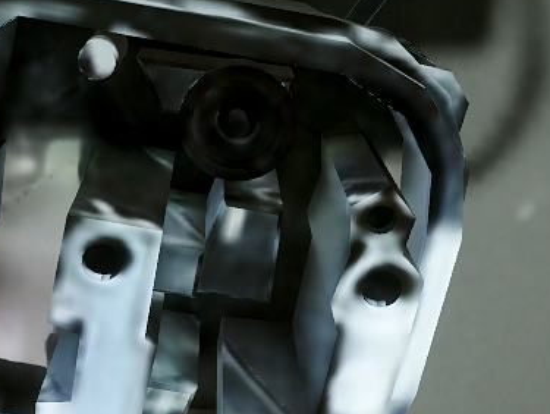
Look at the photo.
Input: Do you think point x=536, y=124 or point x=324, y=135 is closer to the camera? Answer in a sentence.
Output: When point x=536, y=124 and point x=324, y=135 are compared by distance to the camera, the closer is point x=324, y=135.
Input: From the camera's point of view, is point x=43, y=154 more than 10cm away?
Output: Yes
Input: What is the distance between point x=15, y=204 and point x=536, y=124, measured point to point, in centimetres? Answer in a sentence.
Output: A straight line from point x=15, y=204 to point x=536, y=124 would be 15.7cm long.
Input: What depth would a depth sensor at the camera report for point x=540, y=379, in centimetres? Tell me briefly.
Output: The camera is separated from point x=540, y=379 by 30.8cm.
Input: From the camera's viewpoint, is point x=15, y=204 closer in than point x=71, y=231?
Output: No
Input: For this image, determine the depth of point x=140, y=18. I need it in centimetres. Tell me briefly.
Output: The estimated depth of point x=140, y=18 from the camera is 17.5cm.
